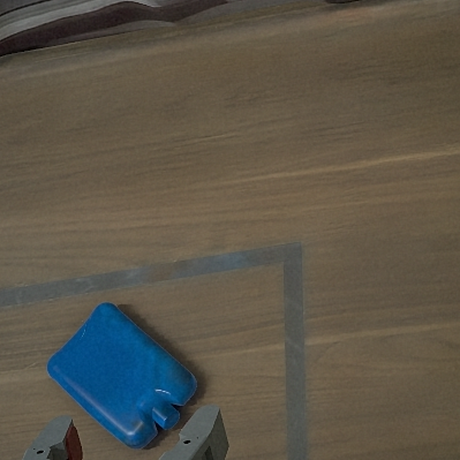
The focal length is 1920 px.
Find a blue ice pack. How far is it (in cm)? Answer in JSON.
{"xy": [118, 382], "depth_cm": 174.4}
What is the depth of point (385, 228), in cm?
176.1
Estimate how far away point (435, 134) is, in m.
1.787
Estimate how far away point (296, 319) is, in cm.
174.9
